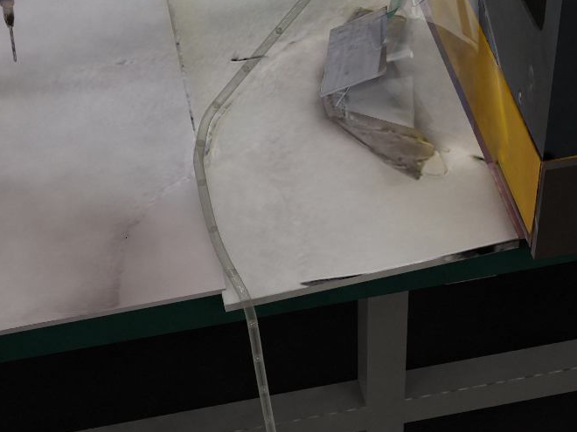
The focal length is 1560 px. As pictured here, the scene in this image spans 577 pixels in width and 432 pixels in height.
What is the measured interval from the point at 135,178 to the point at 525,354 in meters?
0.674

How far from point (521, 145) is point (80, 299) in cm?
30.8

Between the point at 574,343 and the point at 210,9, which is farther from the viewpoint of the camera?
the point at 574,343

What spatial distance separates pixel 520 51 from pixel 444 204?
130mm

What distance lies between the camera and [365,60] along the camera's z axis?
110.6 cm

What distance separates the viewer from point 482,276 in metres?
1.081

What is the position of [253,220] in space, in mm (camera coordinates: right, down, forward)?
(-24, 3, 1076)

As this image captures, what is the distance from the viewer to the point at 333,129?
1137mm

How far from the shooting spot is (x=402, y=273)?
1061 mm

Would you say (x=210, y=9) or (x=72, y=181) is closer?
(x=72, y=181)

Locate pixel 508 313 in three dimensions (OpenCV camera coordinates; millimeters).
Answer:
(281, 125, 1993)

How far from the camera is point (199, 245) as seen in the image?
3.470 feet

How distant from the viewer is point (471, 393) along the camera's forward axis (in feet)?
5.341

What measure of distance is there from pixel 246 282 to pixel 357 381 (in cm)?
61.7

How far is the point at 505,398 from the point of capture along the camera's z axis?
64.85 inches

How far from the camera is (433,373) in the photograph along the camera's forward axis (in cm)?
163.5

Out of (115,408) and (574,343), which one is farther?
(115,408)
